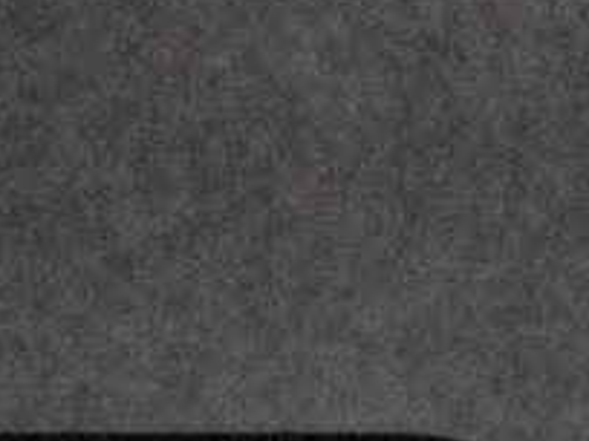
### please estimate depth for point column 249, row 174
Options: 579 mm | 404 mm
404 mm

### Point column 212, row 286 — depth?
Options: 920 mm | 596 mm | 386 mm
386 mm

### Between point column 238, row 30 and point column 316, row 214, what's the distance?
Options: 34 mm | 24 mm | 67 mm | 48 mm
67 mm

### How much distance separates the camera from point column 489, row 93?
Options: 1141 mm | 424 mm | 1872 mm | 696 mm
424 mm

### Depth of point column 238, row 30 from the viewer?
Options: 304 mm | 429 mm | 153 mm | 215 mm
429 mm

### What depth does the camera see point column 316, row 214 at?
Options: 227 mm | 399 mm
399 mm

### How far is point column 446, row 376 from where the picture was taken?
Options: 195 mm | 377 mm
377 mm

